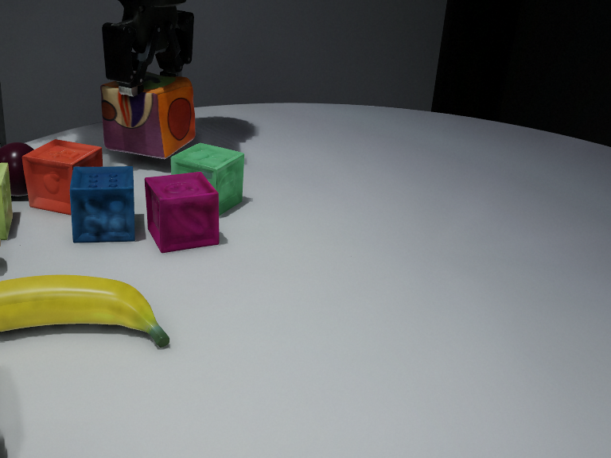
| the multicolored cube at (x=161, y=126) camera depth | 798 millimeters |
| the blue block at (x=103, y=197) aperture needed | 54 millimeters |
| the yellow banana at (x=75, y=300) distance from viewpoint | 521 millimeters |
